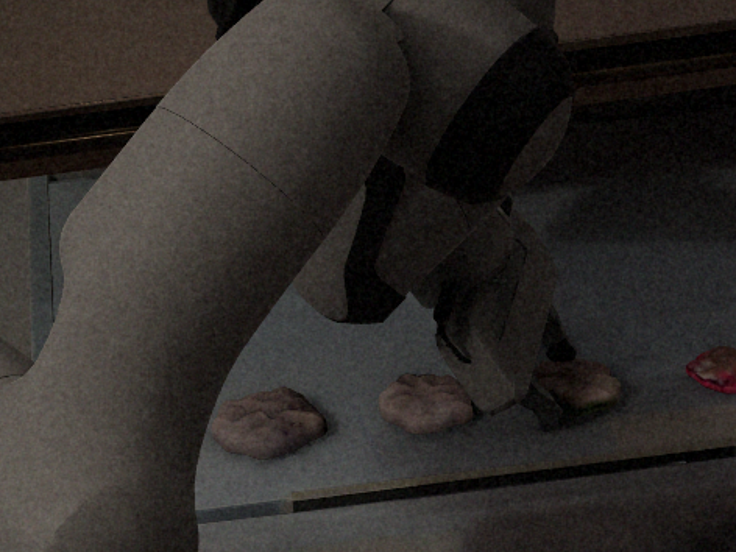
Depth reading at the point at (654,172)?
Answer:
Approx. 2.23 metres.
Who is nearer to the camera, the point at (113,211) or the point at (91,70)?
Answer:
The point at (113,211).
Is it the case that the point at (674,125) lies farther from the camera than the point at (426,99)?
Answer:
Yes.
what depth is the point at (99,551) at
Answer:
Approx. 1.15 metres.
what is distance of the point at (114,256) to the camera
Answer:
Approx. 1.22 metres.
